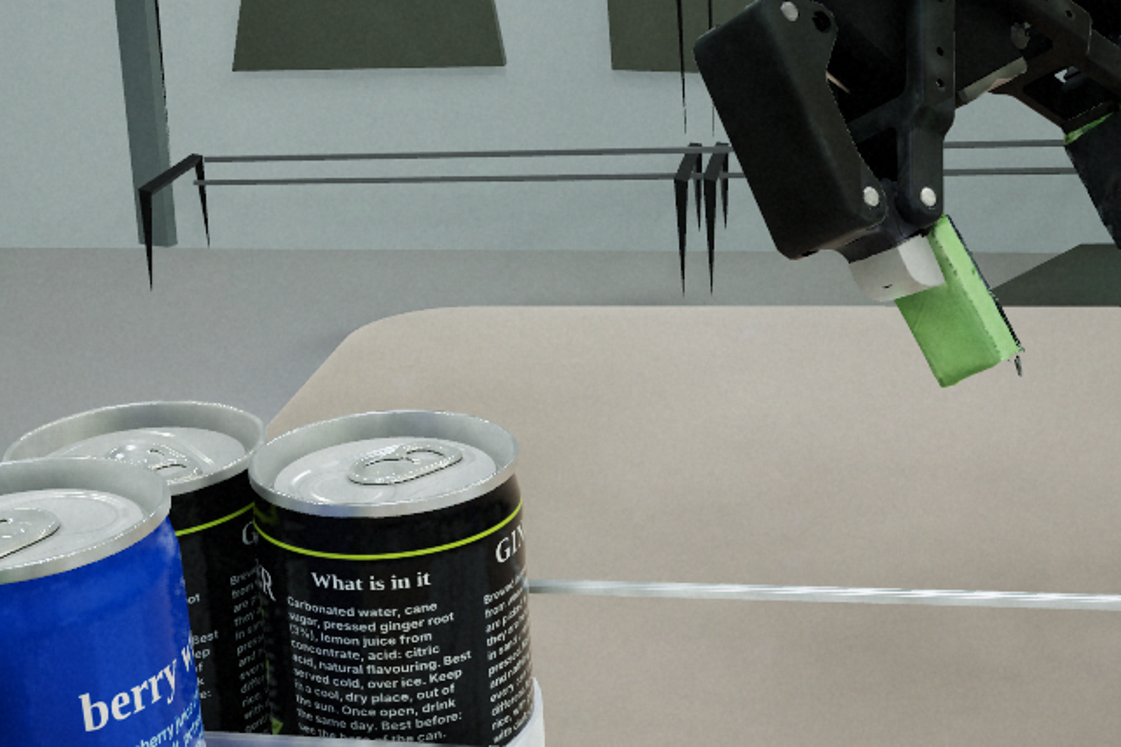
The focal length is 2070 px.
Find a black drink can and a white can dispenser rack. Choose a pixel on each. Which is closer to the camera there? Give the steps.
Black drink can: at (395, 648), depth ≈ 38.0 cm
White can dispenser rack: at (758, 590), depth ≈ 42.8 cm
Depths: 38.0 < 42.8
Closer to the camera: black drink can
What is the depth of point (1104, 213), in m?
0.567
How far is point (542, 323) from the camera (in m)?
0.911
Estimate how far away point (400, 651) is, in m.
0.380
